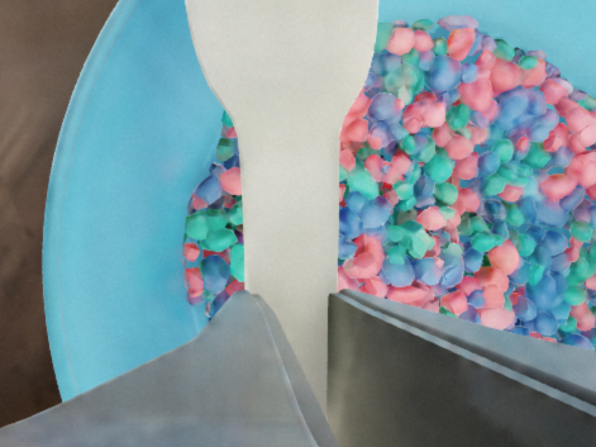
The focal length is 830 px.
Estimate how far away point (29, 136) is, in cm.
21.7
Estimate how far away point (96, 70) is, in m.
0.15
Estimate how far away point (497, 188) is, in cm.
20.6
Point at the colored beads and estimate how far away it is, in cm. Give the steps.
Pixel: (430, 233)
Endpoints: (432, 206), (432, 299)
Size in the image = 299 - 206 = 93 px
Actual size ≈ 2.3 cm
Distance = focal length · actual size / size in the image = 830 · 2.3 / 93 = 20.5 cm
